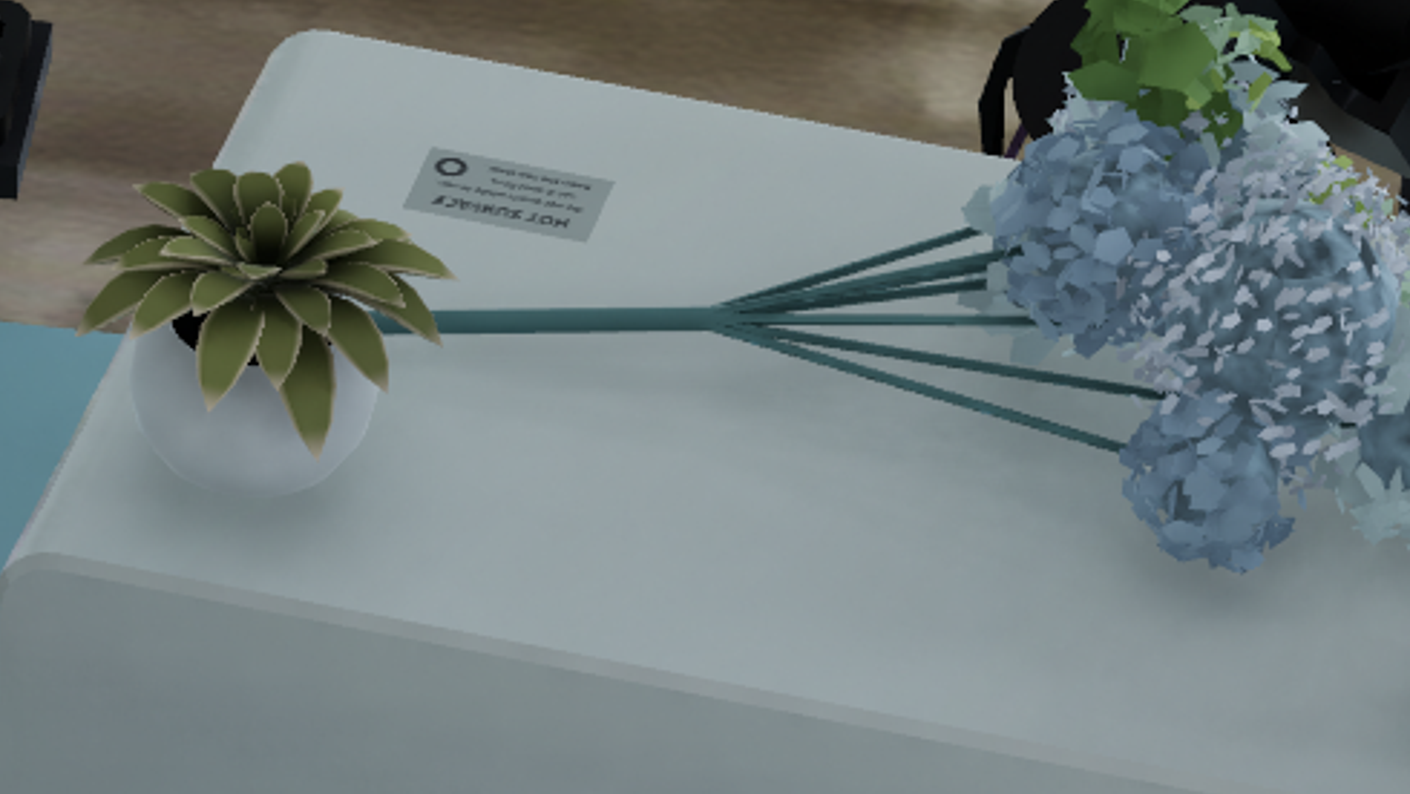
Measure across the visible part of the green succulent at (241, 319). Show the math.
Actual size ≈ 7.5 cm
Endpoints: (144, 434), (339, 205)
Size in pixels = √((339 - 144)² + (434 - 205)²) = 301 px
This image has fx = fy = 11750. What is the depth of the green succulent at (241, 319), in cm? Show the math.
Distance = focal length · actual size / size in pixels = 11750 · 7.5 / 301 = 292.8 cm
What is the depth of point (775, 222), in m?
3.028
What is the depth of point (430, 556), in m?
2.896
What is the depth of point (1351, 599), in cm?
291.5
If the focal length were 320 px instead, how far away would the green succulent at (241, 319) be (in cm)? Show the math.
Distance = focal length · actual size / size in pixels = 320 · 7.5 / 301 = 8.0 cm
